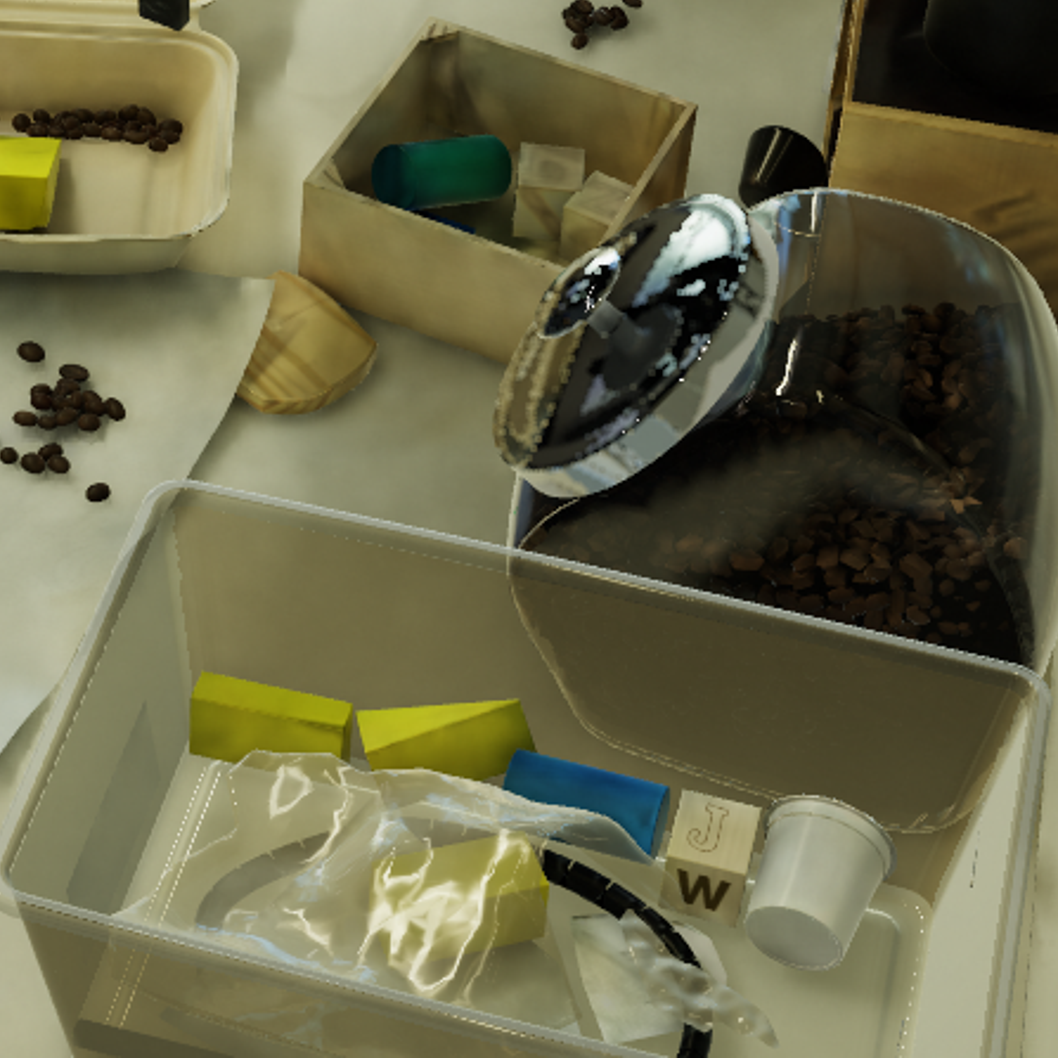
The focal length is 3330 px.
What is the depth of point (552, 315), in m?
1.206
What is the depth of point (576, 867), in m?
1.202
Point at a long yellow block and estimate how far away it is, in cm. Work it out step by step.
Position in the image: (306, 718)
Edge pixels: (189, 711), (350, 745)
Span in the image = sqrt((350 - 189)^2 + (745 - 711)^2) = 165 px
Physical span: about 6.1 cm
Depth = focal length * physical span / span in the image = 3330 * 6.1 / 165 = 123.1 cm
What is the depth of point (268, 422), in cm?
139.1
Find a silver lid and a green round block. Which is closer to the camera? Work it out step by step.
Silver lid: at (692, 306), depth: about 118.4 cm
Green round block: at (429, 176), depth: about 144.1 cm
Comparison: 118.4 < 144.1
Closer: silver lid
